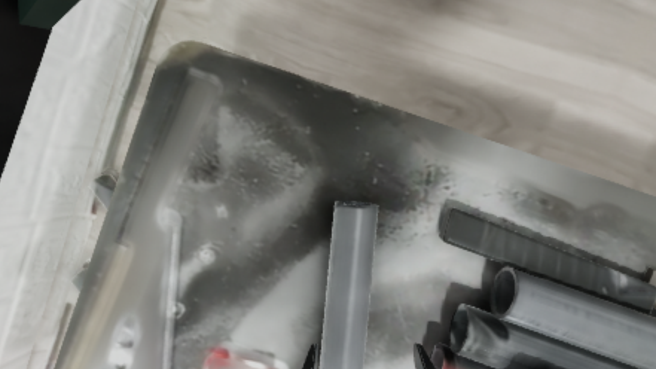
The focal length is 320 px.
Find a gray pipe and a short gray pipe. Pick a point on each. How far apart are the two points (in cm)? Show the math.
Gray pipe: at (600, 331), depth ≈ 13.8 cm
Short gray pipe: at (357, 276), depth ≈ 14.8 cm
Gap in the image plane ≈ 10.6 cm
Depth gap = 14.8 - 13.8 = 1.0 cm
Straight-line distance = √(gap in the image plane² + depth gap²) = √(10.6² + 1.0²) = 10.6 cm
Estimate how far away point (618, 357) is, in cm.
14.1
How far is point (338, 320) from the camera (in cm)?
14.8
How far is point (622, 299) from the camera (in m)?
0.15
